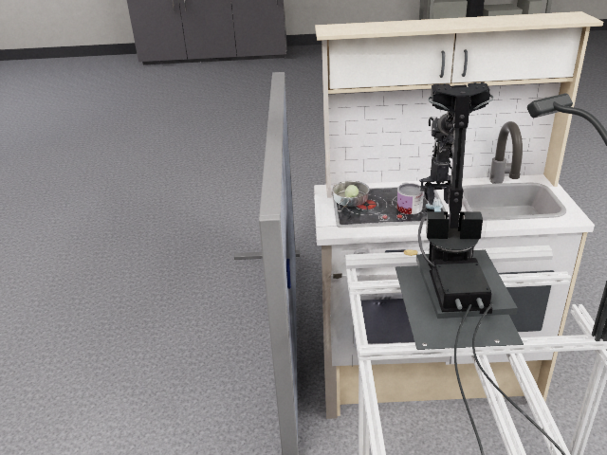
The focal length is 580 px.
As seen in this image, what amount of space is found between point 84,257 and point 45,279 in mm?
190

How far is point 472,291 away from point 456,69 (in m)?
0.59

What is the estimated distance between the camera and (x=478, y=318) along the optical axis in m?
1.10

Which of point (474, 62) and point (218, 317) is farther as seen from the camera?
point (218, 317)

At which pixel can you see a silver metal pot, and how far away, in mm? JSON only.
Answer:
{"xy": [337, 191], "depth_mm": 1554}

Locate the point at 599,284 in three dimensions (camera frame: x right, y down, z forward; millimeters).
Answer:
(1127, 218, 2203)

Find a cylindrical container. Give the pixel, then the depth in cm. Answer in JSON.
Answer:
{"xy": [415, 206], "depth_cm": 143.9}

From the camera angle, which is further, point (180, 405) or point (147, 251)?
point (147, 251)

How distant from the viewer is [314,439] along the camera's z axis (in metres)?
1.66

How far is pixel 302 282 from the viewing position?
2.30m

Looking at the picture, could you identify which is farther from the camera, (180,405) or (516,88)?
(180,405)

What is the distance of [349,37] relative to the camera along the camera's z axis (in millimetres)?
1302

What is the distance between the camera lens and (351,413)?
5.684 feet

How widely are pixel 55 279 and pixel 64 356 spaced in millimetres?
504

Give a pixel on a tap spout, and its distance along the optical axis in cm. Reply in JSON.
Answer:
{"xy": [513, 172], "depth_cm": 143.5}

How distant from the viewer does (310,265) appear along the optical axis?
239.5 cm

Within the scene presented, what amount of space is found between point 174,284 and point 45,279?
0.56 meters

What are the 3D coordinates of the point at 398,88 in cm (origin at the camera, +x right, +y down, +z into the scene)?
(23.2, -33.9, 141.2)

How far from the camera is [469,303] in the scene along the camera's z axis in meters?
1.10

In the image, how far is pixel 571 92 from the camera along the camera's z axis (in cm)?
142.2
